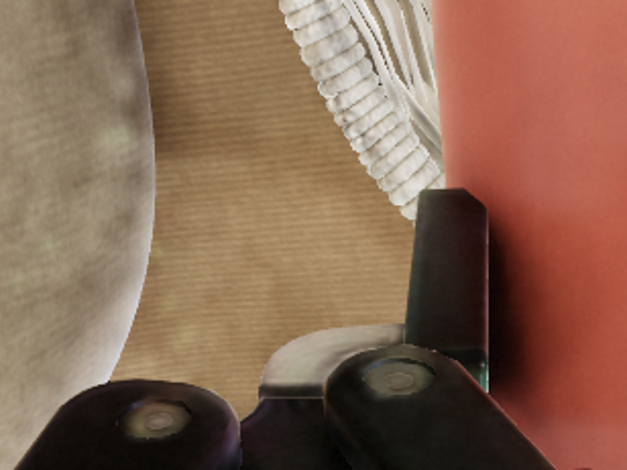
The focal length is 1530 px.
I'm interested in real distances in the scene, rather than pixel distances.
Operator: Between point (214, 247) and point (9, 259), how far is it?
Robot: 6.4 inches
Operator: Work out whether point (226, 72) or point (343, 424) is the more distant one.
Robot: point (226, 72)
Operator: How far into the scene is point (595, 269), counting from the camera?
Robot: 5.7 inches
